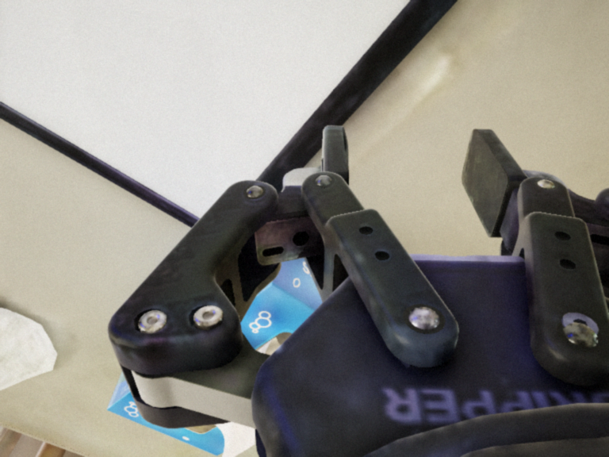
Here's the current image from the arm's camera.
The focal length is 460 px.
<question>So how far away from us is pixel (227, 393) in this picture? A rough figure will do.</question>
<answer>Approx. 3 in</answer>
<question>Find the depth of pixel (196, 98). A rough figure will do.</question>
<answer>Approx. 12 in</answer>
<question>Does pixel (523, 99) appear deeper in the image than pixel (568, 209)?</question>
<answer>Yes</answer>
<question>is pixel (478, 362) further away than 2 in from cam</question>
<answer>Yes</answer>
<question>distance from pixel (196, 98) to pixel (523, 99)? A rough figure will do.</question>
<answer>Approx. 8 in</answer>
<question>Which is closer to where the photo was taken from, pixel (361, 63) or pixel (118, 140)?</question>
<answer>Pixel (361, 63)</answer>
<question>Between pixel (568, 209) and pixel (478, 362), what's the distance? A rough figure will do.</question>
<answer>Approx. 2 in</answer>
